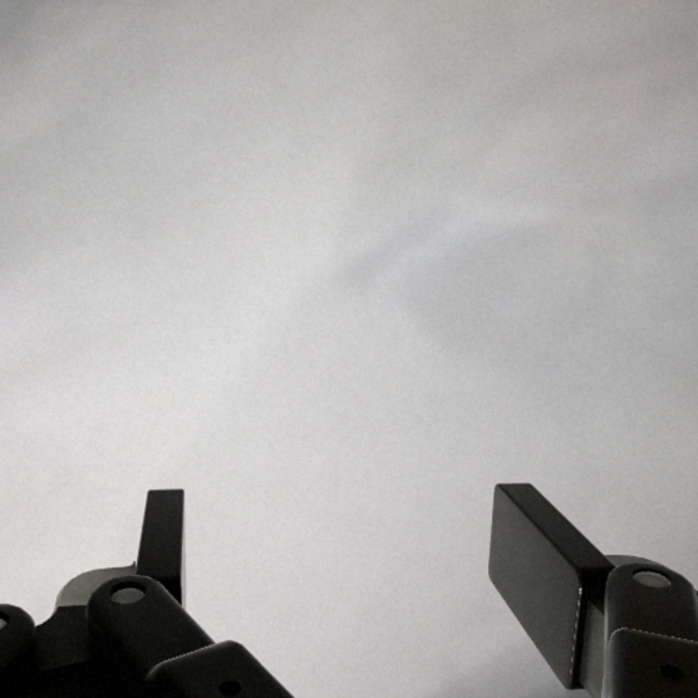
Query: How far apart sideways are the gripper tips and the surface at (541, 254), and in what direction? Tell me briefly.
Result: 0.134 meters to the right, roughly.
Query: How far apart sideways are the gripper tips and the surface at (151, 74), and in what direction? Tell me briefly.
Result: 0.045 meters to the left, roughly.
Query: How far apart sideways are the gripper tips and the surface at (424, 388), and in what direction? Tell me briefly.
Result: 0.083 meters to the right, roughly.
